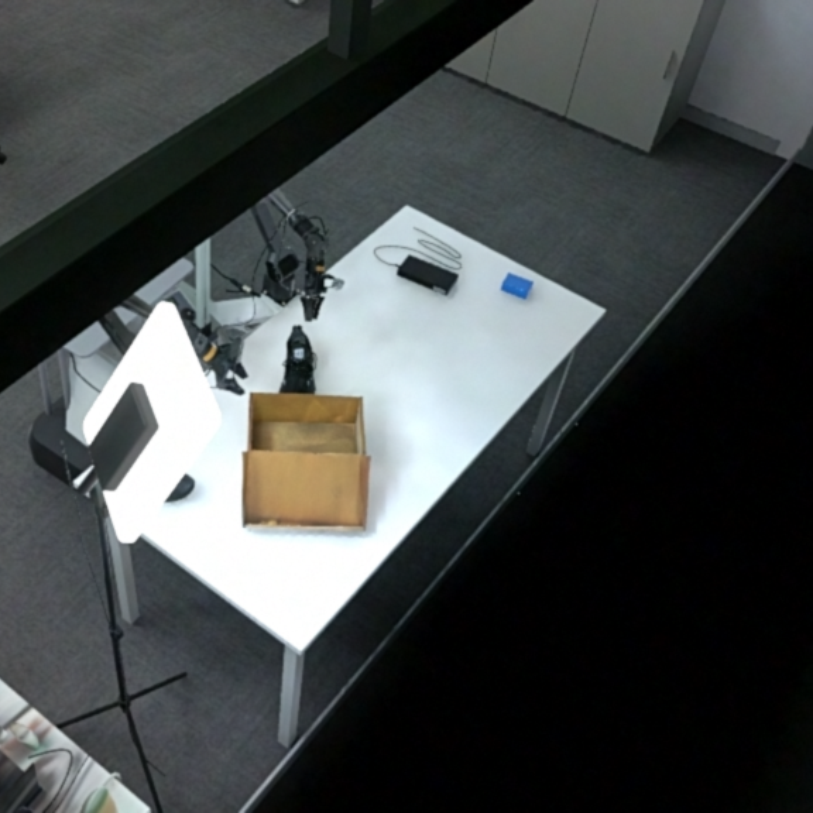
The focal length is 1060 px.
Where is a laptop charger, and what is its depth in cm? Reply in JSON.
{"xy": [434, 277], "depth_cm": 347.9}
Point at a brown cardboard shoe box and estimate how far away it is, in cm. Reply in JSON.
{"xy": [316, 465], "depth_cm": 285.7}
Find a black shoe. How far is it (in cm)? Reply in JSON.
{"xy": [299, 345], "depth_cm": 324.1}
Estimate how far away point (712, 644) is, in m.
2.570
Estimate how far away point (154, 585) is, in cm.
356.5
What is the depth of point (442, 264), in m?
3.567
